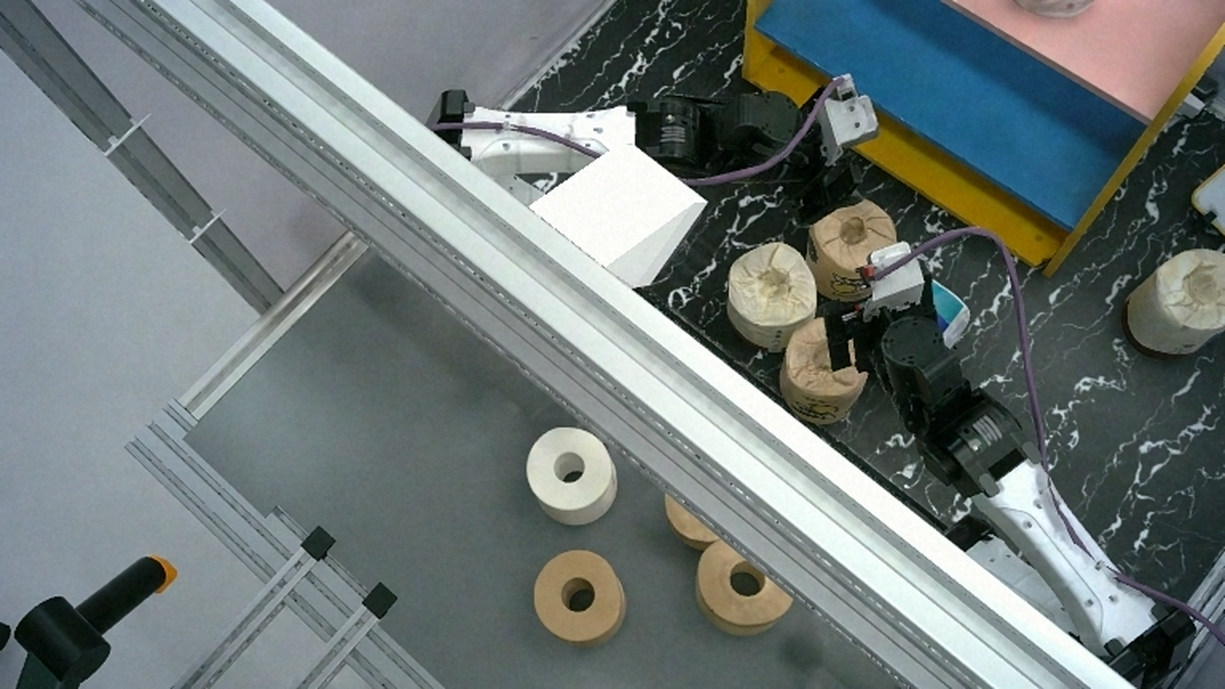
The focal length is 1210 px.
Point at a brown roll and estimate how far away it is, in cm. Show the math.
Position in the image: (603, 608)
Edge pixels: (546, 564), (614, 632)
Apparent span = √((614 - 546)² + (632 - 564)²) = 96 px
Real span ≈ 11.7 cm
Distance from the camera = focal length · real span / apparent span = 1210 · 11.7 / 96 = 147.5 cm
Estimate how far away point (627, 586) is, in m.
1.516
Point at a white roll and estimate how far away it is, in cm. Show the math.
Position in the image: (570, 501)
Edge pixels: (534, 494), (609, 456)
Apparent span = √((609 - 534)² + (494 - 456)²) = 84 px
Real span ≈ 10.0 cm
Distance from the camera = focal length · real span / apparent span = 1210 · 10.0 / 84 = 144.0 cm
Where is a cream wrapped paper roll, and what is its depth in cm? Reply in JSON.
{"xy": [1182, 303], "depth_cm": 146.6}
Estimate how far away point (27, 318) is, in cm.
251.8
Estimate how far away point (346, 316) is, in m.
1.655
